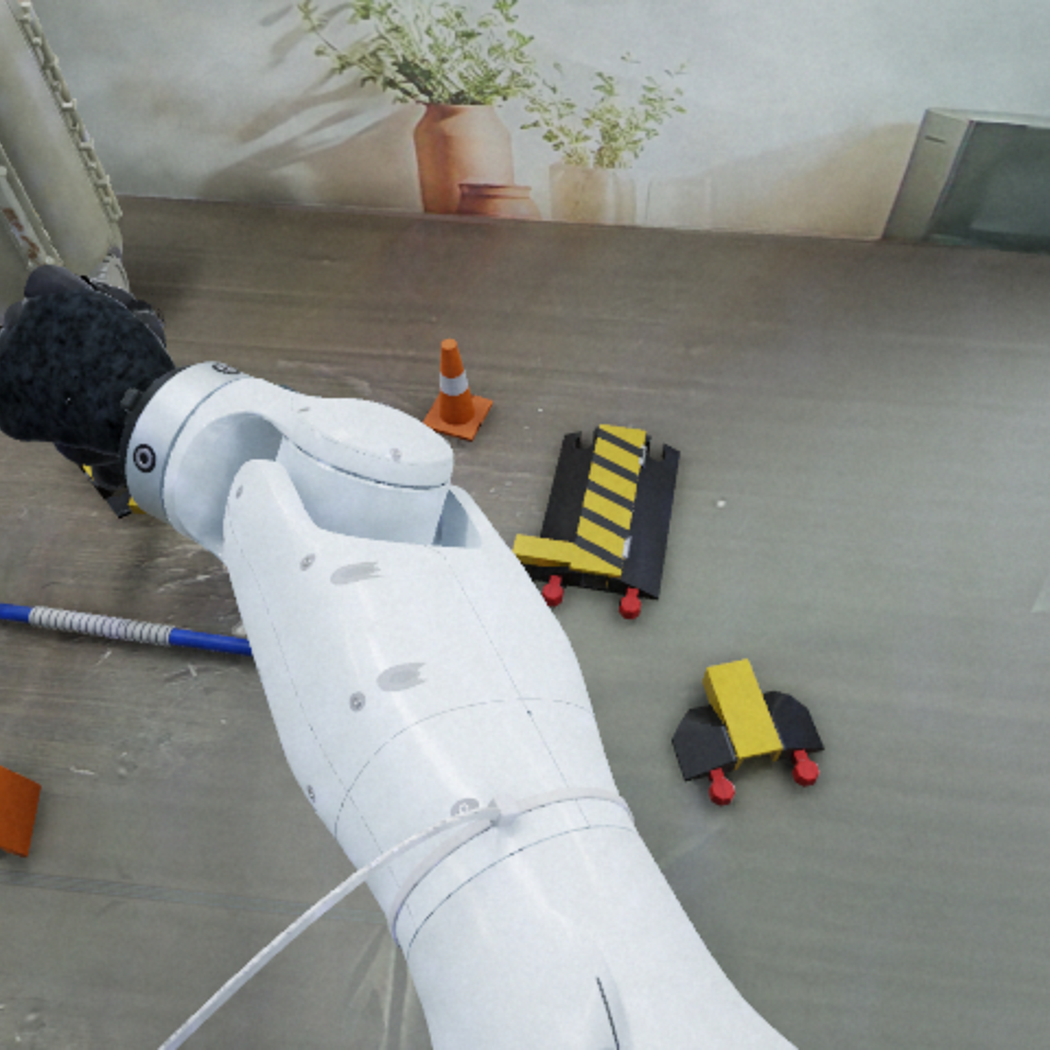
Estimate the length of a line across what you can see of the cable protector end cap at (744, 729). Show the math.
Actual size ≈ 8.6 cm
Opposite edges: (674, 746), (809, 714)
Size in the image = √((809 - 674)² + (746 - 714)²) = 139 px
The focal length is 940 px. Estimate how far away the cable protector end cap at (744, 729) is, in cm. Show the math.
Distance = focal length × actual size / size in the image = 940 × 8.6 / 139 = 58.2 cm
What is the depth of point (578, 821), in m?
0.28
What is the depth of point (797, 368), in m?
0.75
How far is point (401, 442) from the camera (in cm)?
39.0
